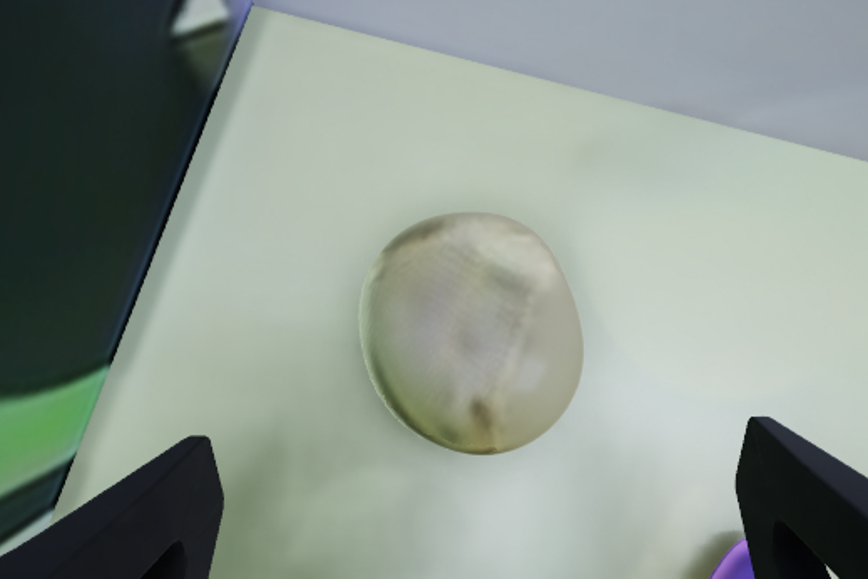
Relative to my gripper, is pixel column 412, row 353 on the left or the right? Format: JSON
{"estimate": "left"}

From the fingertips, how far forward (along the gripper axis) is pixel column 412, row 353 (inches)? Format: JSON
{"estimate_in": 1.8}

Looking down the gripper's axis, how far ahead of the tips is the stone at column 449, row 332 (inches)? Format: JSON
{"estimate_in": 1.8}

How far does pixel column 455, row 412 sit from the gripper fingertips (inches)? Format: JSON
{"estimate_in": 1.6}

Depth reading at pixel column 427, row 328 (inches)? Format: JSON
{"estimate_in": 6.3}

